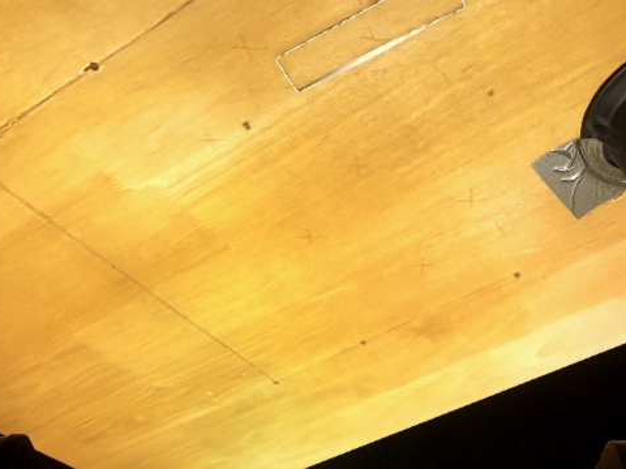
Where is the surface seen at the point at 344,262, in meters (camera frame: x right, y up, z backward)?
(0.023, -0.020, -0.480)

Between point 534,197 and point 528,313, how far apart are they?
0.13m

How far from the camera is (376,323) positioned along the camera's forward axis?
1.745 feet

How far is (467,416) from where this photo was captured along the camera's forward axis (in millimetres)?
899

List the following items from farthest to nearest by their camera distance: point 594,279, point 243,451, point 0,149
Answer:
point 243,451
point 594,279
point 0,149

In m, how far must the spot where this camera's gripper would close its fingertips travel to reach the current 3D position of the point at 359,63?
0.28

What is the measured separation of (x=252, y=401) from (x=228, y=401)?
21 mm

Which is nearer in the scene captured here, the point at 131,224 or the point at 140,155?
the point at 140,155

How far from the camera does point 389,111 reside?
39.3cm

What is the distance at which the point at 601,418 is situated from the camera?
824mm

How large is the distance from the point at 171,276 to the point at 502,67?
261 mm

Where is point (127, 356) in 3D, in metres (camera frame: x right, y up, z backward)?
(-0.146, -0.096, -0.534)

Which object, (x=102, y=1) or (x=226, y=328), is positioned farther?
(x=226, y=328)

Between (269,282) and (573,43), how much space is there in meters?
0.26

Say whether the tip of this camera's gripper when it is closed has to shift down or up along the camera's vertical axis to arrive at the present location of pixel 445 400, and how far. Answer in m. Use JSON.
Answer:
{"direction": "down", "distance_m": 0.127}

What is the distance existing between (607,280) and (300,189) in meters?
0.26

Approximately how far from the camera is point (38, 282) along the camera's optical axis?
18.44 inches

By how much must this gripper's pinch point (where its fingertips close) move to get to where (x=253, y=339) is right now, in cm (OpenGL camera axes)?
(-4.8, -5.6, -41.9)

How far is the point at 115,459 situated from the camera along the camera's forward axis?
64.3cm

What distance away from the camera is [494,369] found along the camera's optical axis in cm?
59.2

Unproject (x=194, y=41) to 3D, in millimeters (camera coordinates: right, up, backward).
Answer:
(-62, 101, -353)

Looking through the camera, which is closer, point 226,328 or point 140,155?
point 140,155

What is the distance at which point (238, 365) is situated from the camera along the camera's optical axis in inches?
21.86

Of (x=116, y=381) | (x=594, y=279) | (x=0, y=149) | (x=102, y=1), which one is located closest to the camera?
(x=102, y=1)

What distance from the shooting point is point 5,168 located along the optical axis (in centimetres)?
40.0

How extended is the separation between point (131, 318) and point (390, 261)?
0.20 meters

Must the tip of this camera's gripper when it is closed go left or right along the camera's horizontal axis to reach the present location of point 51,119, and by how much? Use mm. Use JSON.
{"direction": "left", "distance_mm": 146}
